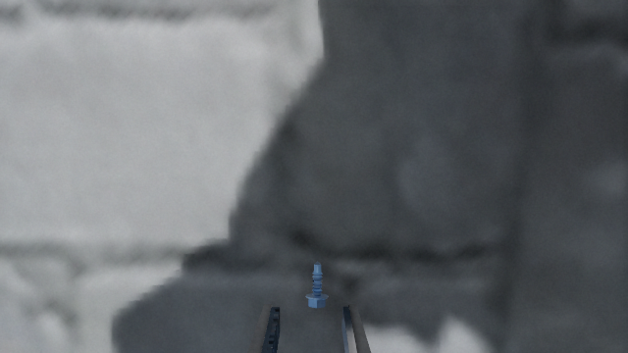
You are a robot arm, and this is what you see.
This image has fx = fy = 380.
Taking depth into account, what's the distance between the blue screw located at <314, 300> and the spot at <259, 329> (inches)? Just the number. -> 1.2
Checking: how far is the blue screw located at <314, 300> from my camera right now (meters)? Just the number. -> 0.173
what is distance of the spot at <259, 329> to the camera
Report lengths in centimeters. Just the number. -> 15.3
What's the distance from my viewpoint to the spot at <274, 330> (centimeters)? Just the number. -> 15.3
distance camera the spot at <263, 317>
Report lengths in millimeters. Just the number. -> 162
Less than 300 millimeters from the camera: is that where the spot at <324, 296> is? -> Yes
